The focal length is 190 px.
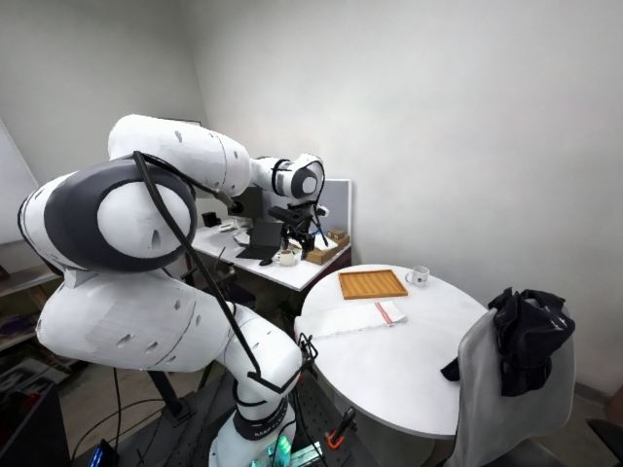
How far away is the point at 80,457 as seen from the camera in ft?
1.453

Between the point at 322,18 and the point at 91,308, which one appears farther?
the point at 322,18

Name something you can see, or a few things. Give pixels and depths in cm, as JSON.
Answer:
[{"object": "dark jacket", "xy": [547, 329], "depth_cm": 48.6}, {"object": "white cloth", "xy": [339, 320], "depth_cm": 92.2}, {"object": "wooden tray", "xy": [356, 284], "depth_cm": 116.5}, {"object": "laptop", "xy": [263, 240], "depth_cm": 177.6}]

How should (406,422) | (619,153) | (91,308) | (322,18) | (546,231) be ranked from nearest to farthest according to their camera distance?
1. (91,308)
2. (406,422)
3. (619,153)
4. (546,231)
5. (322,18)

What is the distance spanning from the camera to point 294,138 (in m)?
1.745

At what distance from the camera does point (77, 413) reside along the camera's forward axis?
4.199ft

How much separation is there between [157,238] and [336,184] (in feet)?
5.045

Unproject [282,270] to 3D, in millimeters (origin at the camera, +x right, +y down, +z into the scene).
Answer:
(-206, 269, 1378)

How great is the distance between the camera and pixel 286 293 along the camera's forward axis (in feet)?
7.474

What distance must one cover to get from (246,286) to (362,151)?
6.688ft

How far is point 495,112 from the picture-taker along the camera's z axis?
0.996m

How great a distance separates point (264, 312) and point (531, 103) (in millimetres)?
2388

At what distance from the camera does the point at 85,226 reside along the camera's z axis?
0.459 feet

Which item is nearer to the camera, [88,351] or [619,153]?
[88,351]

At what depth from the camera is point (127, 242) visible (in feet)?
0.511

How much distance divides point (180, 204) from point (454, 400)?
911mm

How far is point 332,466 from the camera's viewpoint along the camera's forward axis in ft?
1.591

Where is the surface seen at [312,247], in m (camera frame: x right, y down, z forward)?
(0.005, 0.048, 0.651)
